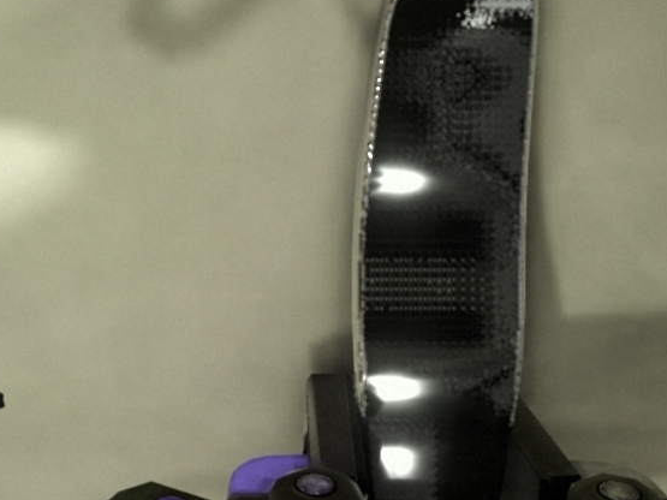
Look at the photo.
Q: Looking at this photo, what's the depth of point x=142, y=19? In metres, please. Answer in JSON.
A: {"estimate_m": 0.135}
Q: What is the distance between the camera and point x=329, y=55? In metres, please. Answer in JSON.
A: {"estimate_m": 0.139}
Q: camera to point x=6, y=172 distance pls
In metres, please. Answer in JSON.
A: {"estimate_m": 0.144}
Q: Between point x=194, y=275 and point x=597, y=72, how far is it? In metres, please. Answer in JSON.
A: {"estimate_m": 0.069}
Q: If you measured straight from point x=6, y=172 to point x=329, y=55 with a ruler, what would you get? In metres, please. Answer in JSON.
A: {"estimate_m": 0.053}
Q: Depth to point x=194, y=275, please. In metres, please. Answer in JSON.
A: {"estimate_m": 0.155}
Q: How far is point x=142, y=19 from point x=666, y=281? In metres, please. Answer in JSON.
A: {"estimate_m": 0.094}
Q: From the camera's point of view, is point x=666, y=281 more than 0.086 meters away? Answer in JSON.
A: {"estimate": true}
